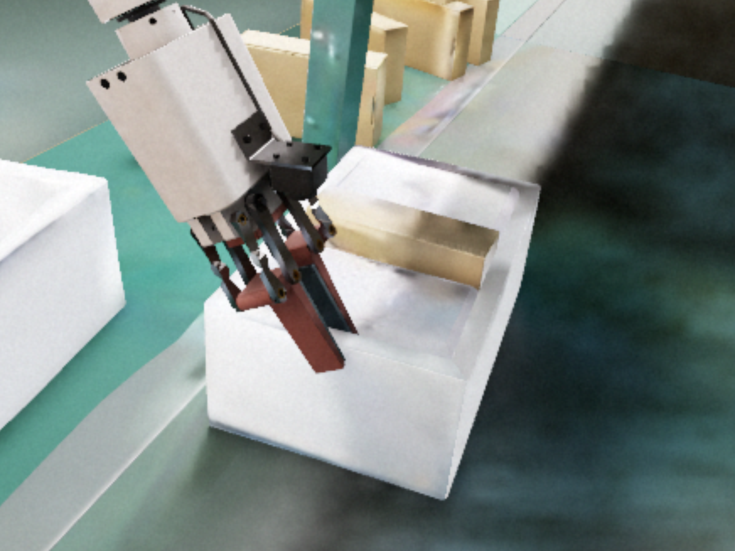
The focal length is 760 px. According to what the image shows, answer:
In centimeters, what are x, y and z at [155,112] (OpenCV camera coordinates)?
(-9.8, -7.7, 36.7)

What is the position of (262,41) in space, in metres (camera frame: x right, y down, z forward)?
(-0.121, -0.275, 0.896)

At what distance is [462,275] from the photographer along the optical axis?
21.26 inches

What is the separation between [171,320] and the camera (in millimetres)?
640

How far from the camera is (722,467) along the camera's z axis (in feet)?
1.756

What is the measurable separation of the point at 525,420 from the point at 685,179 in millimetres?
510

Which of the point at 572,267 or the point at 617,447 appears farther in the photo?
the point at 572,267

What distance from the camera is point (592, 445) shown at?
1.798 ft

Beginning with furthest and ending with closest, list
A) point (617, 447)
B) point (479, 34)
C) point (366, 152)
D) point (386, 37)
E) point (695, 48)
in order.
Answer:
1. point (695, 48)
2. point (479, 34)
3. point (386, 37)
4. point (366, 152)
5. point (617, 447)

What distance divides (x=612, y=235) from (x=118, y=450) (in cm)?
53.1

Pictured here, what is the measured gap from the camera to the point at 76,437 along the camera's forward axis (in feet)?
1.757

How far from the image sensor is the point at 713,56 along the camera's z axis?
1360 millimetres

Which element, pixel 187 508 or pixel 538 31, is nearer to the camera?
pixel 187 508

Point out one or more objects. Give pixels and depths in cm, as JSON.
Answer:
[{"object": "white box", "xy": [366, 411], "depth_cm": 48.3}]

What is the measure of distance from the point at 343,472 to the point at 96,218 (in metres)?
0.259

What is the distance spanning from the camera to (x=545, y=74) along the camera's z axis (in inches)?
47.19

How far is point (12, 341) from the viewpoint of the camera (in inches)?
20.60

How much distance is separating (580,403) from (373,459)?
182 mm
